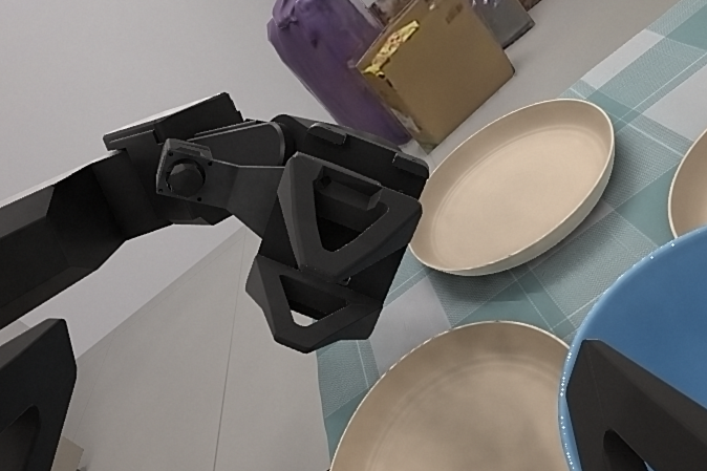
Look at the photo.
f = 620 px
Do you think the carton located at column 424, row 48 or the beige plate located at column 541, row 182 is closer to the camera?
the beige plate

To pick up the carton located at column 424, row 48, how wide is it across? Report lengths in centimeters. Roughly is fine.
34 cm

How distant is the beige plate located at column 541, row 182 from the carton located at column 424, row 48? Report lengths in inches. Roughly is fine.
46 in

